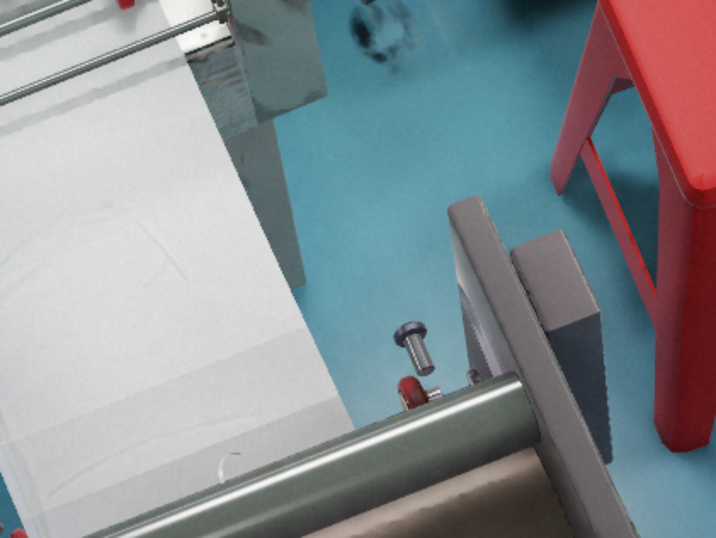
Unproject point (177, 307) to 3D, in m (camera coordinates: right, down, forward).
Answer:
(-0.159, 0.034, 3.987)

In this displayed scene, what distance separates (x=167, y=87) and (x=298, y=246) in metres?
0.674

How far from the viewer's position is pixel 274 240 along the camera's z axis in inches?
185.24

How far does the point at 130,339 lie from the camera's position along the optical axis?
3976mm

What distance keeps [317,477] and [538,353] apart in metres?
0.192

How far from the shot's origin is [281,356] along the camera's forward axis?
3.948m

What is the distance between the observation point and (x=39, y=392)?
3959 millimetres

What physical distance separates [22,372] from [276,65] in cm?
40.9

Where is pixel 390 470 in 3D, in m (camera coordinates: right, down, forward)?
(0.024, 0.152, 3.421)

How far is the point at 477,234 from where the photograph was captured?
3475mm

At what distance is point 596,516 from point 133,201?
81.3cm

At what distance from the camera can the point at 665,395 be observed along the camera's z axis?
4.631 m

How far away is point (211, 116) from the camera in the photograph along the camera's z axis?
165.71 inches

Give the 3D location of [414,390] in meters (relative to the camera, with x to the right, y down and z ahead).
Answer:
(0.046, 0.099, 3.677)

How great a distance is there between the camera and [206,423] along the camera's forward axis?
12.857 ft

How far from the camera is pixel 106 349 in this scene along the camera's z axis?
397.4 cm
